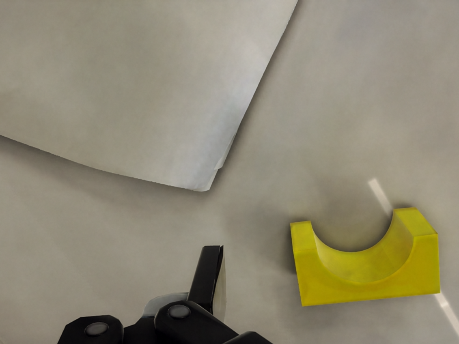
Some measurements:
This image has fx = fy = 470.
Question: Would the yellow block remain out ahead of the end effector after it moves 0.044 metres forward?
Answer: no

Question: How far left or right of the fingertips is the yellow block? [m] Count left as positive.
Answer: -0.026

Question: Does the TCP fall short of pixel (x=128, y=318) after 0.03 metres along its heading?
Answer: yes

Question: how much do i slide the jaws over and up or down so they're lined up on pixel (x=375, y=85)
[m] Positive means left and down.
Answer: [-0.021, -0.054]

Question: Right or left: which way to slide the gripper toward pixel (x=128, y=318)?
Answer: left

